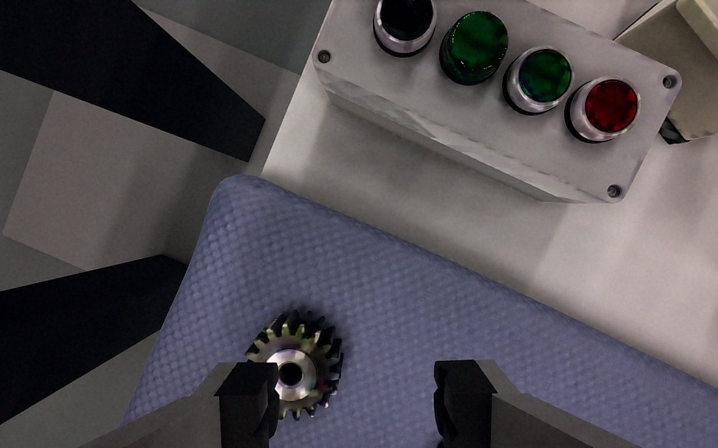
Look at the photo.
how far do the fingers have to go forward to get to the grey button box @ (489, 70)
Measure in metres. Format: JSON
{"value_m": 0.070}

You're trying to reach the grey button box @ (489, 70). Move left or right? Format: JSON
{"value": "right"}

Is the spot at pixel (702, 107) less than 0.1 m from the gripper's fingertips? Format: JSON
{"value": false}

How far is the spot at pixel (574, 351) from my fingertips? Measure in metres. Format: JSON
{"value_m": 0.162}

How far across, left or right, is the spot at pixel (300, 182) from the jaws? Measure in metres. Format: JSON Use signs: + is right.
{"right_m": -0.040}

